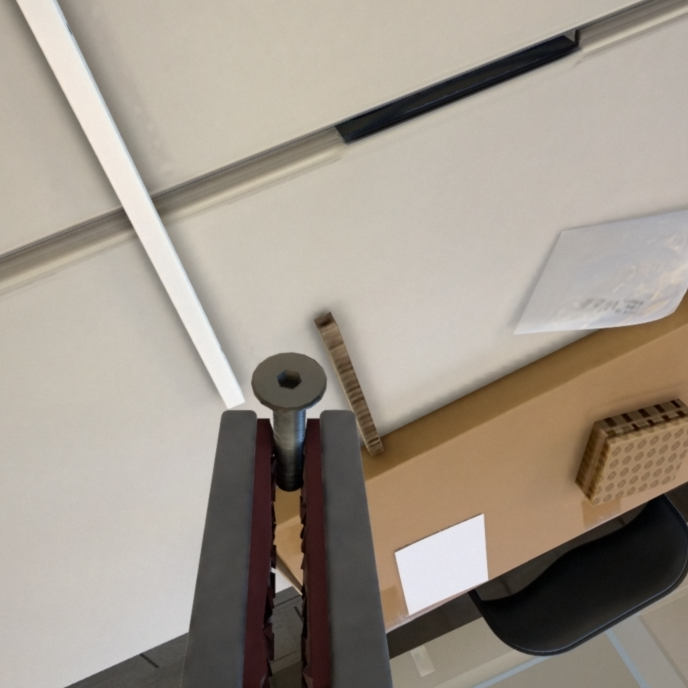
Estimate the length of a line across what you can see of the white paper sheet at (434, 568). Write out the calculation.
Physical size: about 10.7 cm
Endpoints: (401, 583), (485, 546)
Size in the image = sqrt((485 - 401)^2 + (583 - 546)^2) = 92 px
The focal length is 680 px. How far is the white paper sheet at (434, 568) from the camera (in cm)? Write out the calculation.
Depth = focal length * physical size / size in the image = 680 * 10.7 / 92 = 79.1 cm
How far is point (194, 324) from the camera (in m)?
0.47
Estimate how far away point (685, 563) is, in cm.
127.6
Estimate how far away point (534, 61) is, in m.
0.44
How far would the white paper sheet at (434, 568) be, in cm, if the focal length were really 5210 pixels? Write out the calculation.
Depth = focal length * physical size / size in the image = 5210 * 10.7 / 92 = 605.9 cm
